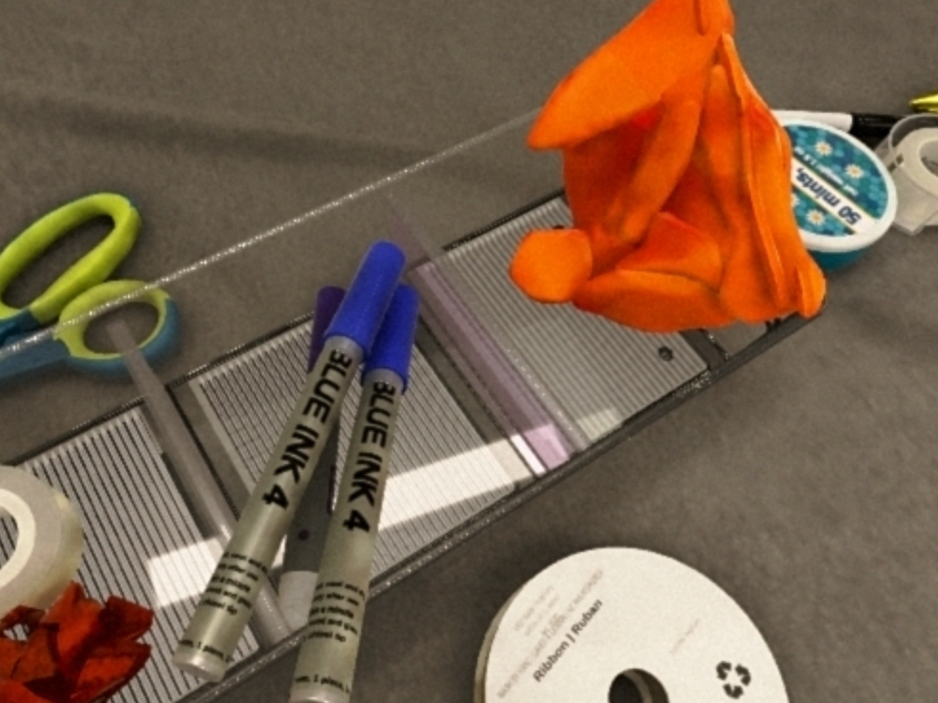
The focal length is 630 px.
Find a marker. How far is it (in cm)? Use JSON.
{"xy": [224, 604], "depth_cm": 16.7}
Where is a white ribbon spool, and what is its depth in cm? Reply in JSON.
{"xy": [583, 623], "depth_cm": 21.2}
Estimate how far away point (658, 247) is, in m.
0.227
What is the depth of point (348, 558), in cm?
17.1
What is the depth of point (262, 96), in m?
0.325
